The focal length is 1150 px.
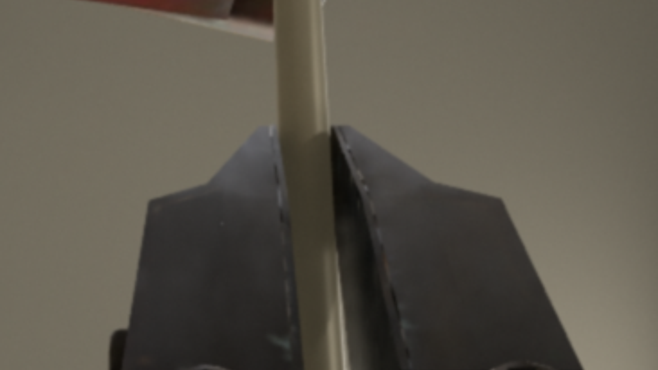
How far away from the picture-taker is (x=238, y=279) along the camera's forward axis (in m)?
0.086

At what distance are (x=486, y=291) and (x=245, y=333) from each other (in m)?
0.018

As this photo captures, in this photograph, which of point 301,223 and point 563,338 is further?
point 301,223

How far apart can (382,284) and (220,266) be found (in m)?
0.012

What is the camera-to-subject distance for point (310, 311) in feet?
0.395

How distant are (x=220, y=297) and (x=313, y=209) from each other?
0.142ft

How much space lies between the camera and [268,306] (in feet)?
0.270

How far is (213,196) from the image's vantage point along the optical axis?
3.88 inches

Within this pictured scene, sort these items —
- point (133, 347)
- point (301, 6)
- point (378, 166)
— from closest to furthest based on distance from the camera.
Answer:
point (133, 347)
point (378, 166)
point (301, 6)

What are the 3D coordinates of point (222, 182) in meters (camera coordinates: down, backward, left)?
(0.000, -0.104, 0.010)

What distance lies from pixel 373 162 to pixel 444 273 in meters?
0.027

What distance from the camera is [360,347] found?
0.101 m

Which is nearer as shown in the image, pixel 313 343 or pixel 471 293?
pixel 471 293

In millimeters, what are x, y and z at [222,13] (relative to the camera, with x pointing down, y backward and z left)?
(-131, -870, 81)

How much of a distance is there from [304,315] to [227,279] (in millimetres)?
36

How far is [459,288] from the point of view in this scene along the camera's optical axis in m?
0.086

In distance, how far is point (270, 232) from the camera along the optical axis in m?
0.092

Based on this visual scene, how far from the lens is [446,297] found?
84 millimetres

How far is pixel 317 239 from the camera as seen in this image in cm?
12.4

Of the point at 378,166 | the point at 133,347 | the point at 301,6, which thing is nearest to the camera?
the point at 133,347

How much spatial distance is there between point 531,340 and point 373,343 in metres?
0.016

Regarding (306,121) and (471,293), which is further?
(306,121)

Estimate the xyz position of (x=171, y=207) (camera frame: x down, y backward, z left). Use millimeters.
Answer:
(2, -96, 13)
